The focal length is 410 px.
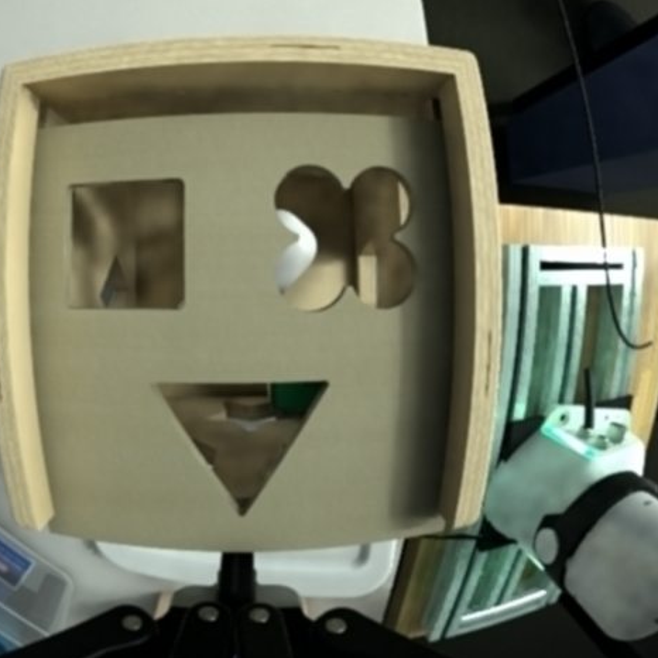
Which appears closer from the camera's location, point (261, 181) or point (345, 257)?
point (261, 181)

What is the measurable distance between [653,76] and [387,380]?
0.933 m

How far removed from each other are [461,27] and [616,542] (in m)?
1.429

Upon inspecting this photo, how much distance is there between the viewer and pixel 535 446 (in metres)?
0.392

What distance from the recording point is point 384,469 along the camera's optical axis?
0.390 feet

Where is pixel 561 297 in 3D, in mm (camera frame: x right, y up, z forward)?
(245, 23, 390)

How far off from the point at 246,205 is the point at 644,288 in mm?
589

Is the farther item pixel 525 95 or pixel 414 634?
pixel 525 95

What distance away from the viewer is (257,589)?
103 millimetres

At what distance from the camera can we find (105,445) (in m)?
0.103

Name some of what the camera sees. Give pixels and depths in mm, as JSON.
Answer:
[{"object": "clear plastic storage bin", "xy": [27, 588], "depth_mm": 214}]

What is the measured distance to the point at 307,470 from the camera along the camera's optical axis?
11.4 cm

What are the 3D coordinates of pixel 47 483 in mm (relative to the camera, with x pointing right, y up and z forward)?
(-82, -52, 100)

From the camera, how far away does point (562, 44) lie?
1.151 metres

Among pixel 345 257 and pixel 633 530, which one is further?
pixel 633 530

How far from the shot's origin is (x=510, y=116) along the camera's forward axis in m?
1.158

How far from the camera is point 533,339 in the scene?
0.391 metres
